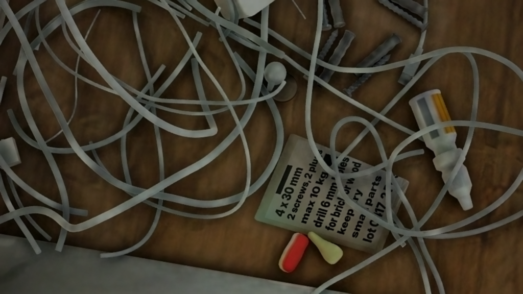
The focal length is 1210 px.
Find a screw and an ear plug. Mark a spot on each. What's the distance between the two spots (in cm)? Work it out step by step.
Screw: pixel (362, 79), depth ≈ 76.6 cm
Ear plug: pixel (298, 250), depth ≈ 73.7 cm
Gap across the image ≈ 11.3 cm
Depth gap = 76.6 - 73.7 = 2.9 cm
Total distance = √(gap across the image² + depth gap²) = √(11.3² + 2.9²) = 11.7 cm
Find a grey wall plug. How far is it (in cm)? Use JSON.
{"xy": [417, 7], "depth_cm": 77.4}
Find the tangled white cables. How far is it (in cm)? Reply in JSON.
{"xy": [272, 72], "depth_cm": 75.7}
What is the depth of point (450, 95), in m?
0.766
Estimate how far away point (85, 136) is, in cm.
77.2
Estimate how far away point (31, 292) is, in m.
0.737
